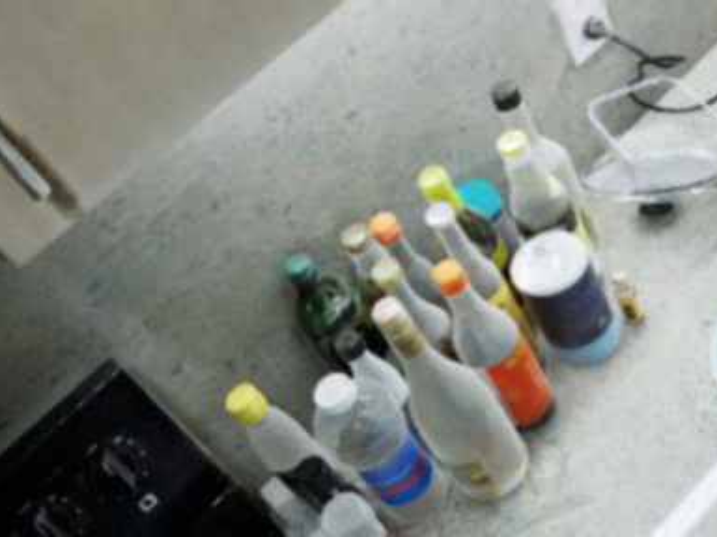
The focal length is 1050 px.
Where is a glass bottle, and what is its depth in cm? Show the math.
Position in the image: (458, 444)
Endpoints: (420, 434), (487, 386)
Apparent size = √((487 - 420)² + (434 - 386)²) = 82 px
Actual size ≈ 8.2 cm
Distance = focal length × actual size / apparent size = 1050 × 8.2 / 82 = 105.0 cm
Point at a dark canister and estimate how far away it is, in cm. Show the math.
Position in the image: (568, 276)
Endpoints: (536, 237), (598, 361)
Apparent size = √((598 - 536)² + (361 - 237)²) = 139 px
Actual size ≈ 16.0 cm
Distance = focal length × actual size / apparent size = 1050 × 16.0 / 139 = 120.9 cm
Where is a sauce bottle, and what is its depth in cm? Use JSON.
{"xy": [521, 401], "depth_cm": 111.5}
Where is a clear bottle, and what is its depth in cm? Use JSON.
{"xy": [417, 483], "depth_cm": 110.2}
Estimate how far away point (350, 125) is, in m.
1.130
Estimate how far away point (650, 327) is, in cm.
119.1
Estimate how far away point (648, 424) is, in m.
1.110
